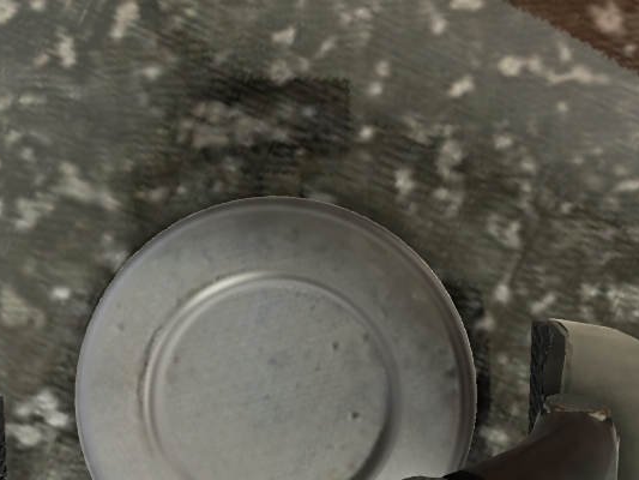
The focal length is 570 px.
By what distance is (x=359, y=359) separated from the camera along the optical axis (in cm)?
14.2

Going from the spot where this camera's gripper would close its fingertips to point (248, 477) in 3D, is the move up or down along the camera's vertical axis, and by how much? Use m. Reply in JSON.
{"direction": "down", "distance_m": 0.019}

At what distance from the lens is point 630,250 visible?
0.143 metres

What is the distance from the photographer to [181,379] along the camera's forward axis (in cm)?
14.3

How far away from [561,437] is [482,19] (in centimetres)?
11.4

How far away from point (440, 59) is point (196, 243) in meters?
0.077

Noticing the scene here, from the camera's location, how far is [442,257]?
0.144 meters

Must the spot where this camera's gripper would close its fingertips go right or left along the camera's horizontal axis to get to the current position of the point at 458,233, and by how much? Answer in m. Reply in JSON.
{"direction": "right", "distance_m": 0.044}

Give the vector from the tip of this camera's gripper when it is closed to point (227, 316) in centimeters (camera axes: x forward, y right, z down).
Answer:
(0.8, -1.4, -2.1)

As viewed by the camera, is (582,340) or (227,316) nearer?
(582,340)

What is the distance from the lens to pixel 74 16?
5.74 inches

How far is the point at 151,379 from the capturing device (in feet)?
0.466

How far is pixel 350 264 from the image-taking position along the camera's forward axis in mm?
141

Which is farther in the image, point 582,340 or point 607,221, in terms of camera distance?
point 607,221

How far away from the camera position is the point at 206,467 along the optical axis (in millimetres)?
143

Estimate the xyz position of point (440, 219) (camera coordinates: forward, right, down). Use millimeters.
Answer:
(144, 31, -5)

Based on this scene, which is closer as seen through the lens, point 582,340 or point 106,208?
point 582,340

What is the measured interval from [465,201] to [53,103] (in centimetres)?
10.7

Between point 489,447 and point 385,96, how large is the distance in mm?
93

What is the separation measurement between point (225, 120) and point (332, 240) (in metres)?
0.041

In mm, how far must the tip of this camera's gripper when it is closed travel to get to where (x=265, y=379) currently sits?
10

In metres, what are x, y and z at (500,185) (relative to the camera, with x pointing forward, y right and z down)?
(0.144, 0.046, -0.014)

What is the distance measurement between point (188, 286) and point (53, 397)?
0.151 ft

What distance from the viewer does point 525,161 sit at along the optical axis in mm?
143

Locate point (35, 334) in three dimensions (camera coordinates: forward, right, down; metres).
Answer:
(0.147, -0.072, 0.024)
